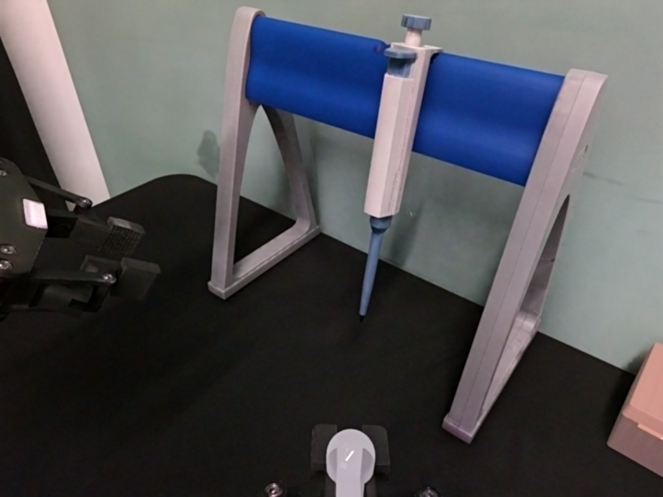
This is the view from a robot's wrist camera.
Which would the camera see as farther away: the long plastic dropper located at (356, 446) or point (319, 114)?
It would be point (319, 114).

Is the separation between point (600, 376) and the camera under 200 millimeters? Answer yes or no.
No.

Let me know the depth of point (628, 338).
Approximately 444 millimeters.

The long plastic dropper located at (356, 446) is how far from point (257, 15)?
About 382 millimeters apart.

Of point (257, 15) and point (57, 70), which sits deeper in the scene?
Point (57, 70) lies farther out.

